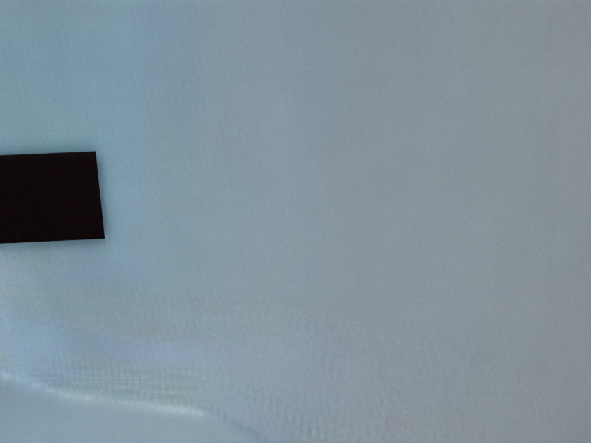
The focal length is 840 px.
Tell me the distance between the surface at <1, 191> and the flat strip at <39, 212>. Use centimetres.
1.1 centimetres
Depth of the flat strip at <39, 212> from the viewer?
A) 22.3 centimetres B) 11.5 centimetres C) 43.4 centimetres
A) 22.3 centimetres
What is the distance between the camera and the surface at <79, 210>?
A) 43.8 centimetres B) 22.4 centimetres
B) 22.4 centimetres
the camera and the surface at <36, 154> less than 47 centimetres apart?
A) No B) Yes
B) Yes
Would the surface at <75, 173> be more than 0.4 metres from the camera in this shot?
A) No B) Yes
A) No
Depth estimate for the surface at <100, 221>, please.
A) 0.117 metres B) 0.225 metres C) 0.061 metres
B) 0.225 metres
